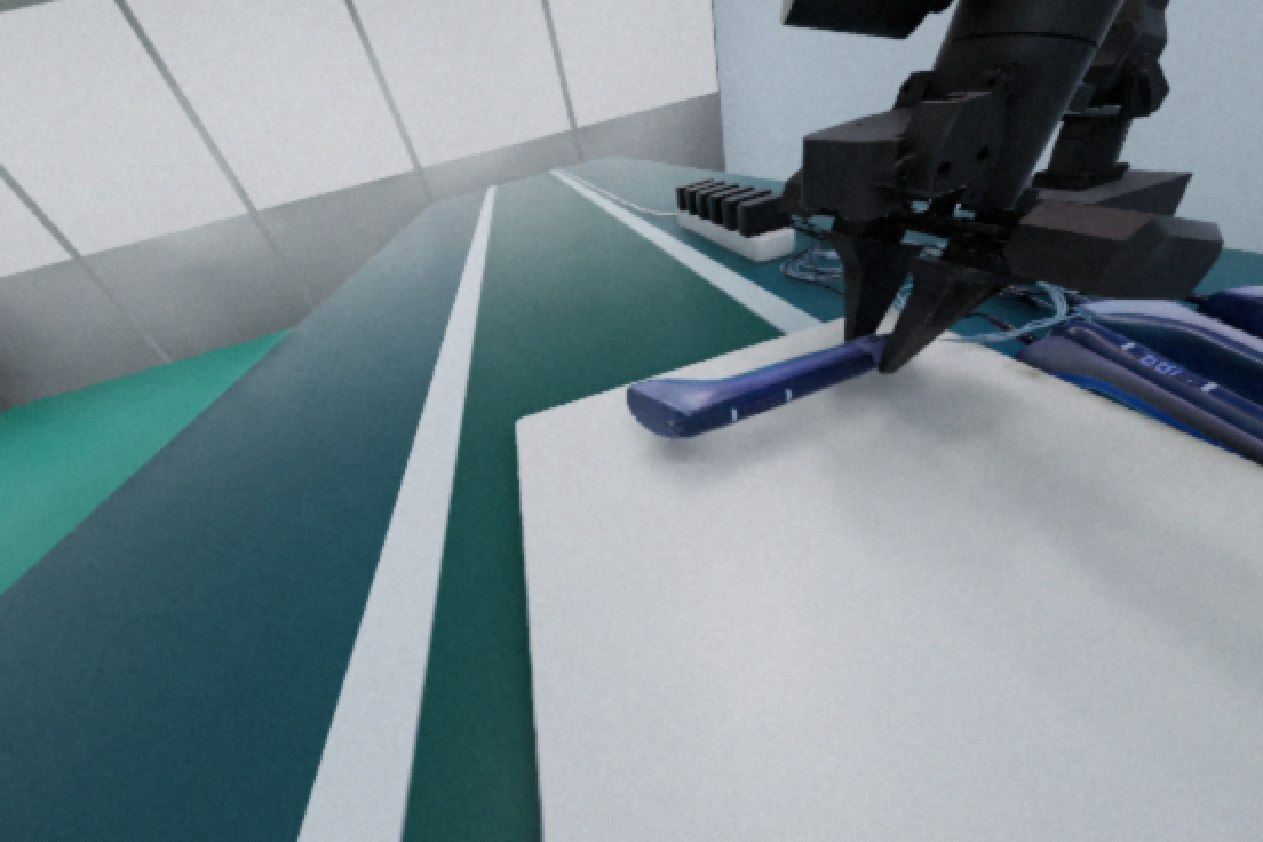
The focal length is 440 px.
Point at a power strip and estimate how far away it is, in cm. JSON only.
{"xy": [749, 211], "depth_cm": 54.6}
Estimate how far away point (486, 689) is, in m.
0.197
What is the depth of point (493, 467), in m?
0.329
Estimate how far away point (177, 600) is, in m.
0.283
